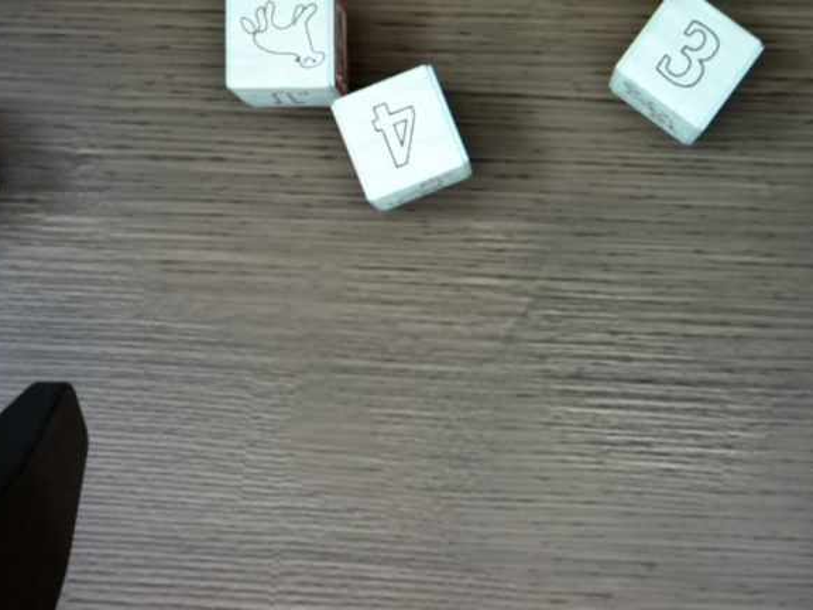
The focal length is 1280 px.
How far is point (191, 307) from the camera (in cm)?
37.8
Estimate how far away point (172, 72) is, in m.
0.38
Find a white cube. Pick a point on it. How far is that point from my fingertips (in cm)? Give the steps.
Where the fingertips would meet: pixel (459, 413), depth ~ 14.7 cm
White cube: pixel (417, 127), depth ~ 34.9 cm
Forward = object depth - fingertip depth = 34.9 - 14.7 = 20.2 cm
Right of the fingertips ~ -1.9 cm
Down from the fingertips ~ -6.1 cm
Total distance = sqrt(forward**2 + right**2 + down**2) = sqrt(20.2**2 + (-1.9)**2 + (-6.1)**2) = 21.2 cm
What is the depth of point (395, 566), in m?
0.38
